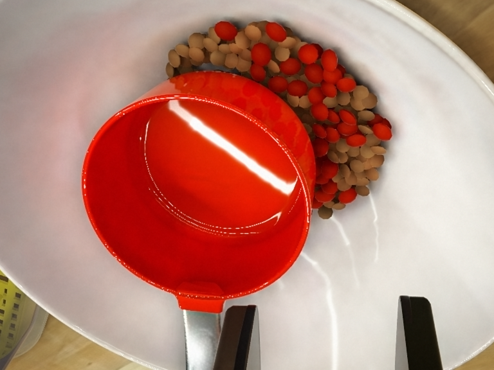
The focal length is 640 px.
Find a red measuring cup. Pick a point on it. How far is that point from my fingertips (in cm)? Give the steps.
Where the fingertips would meet: pixel (326, 336), depth: about 13.6 cm
Red measuring cup: pixel (161, 191), depth: about 23.7 cm
Ahead = object depth - fingertip depth = 23.7 - 13.6 = 10.1 cm
Right of the fingertips: about -6.0 cm
Down from the fingertips: about -2.7 cm
Straight-line distance = sqrt(ahead^2 + right^2 + down^2) = sqrt(10.1^2 + (-6.0)^2 + (-2.7)^2) = 12.1 cm
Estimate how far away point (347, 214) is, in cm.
24.6
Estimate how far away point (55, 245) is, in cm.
22.5
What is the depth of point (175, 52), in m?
0.211
